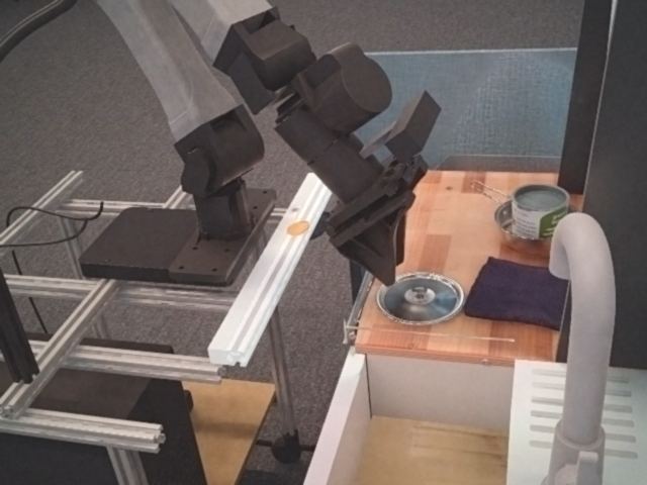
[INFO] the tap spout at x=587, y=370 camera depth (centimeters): 50.6
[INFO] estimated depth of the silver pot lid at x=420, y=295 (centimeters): 81.9
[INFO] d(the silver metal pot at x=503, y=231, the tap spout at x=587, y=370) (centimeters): 39.1
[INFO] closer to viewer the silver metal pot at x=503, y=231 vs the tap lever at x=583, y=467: tap lever
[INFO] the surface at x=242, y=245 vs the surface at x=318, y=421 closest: surface at x=242, y=245
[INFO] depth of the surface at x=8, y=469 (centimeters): 89.2
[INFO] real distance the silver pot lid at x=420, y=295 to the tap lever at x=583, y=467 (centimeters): 35.5
